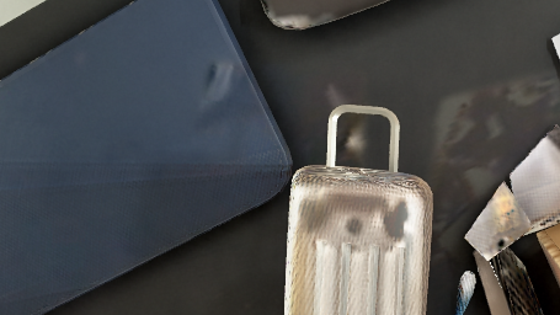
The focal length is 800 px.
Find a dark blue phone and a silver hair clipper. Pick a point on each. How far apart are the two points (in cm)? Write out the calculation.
Dark blue phone: pixel (156, 101), depth ~ 26.5 cm
Silver hair clipper: pixel (366, 303), depth ~ 21.0 cm
Offset in the image plane ~ 8.9 cm
Depth offset = 26.5 - 21.0 = 5.5 cm
Distance = sqrt(offset in the image plane**2 + depth offset**2) = sqrt(8.9**2 + 5.5**2) = 10.5 cm
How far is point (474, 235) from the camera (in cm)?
26.4
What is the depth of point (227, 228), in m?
0.283
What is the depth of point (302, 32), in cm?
26.2
